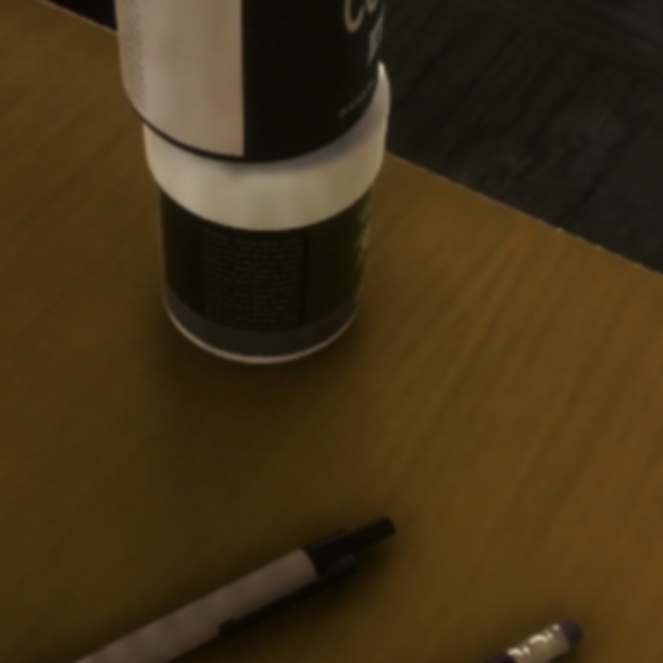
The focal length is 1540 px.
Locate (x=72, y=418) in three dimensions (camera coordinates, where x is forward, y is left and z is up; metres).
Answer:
(0.409, 0.069, -0.023)

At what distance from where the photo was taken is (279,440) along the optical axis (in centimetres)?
40.7

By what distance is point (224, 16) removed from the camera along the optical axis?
12.53 inches

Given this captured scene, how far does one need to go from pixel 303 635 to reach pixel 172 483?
5.4 centimetres

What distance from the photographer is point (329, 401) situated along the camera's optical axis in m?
0.415

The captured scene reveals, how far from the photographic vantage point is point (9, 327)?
0.426m

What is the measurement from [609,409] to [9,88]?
0.700ft

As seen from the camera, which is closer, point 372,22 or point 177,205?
point 372,22

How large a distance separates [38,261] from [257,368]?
7.4cm

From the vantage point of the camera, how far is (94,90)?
1.590 ft

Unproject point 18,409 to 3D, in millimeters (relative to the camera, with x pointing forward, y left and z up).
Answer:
(410, 83, -21)

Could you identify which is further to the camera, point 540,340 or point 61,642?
point 540,340

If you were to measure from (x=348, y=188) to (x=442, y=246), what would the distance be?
0.272 feet

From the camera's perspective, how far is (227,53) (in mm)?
326

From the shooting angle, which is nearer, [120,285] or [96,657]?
[96,657]

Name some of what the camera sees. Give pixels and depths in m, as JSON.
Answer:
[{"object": "round jar", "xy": [233, 298], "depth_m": 0.398}]

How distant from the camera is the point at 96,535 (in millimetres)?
388

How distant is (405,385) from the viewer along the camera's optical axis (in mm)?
419
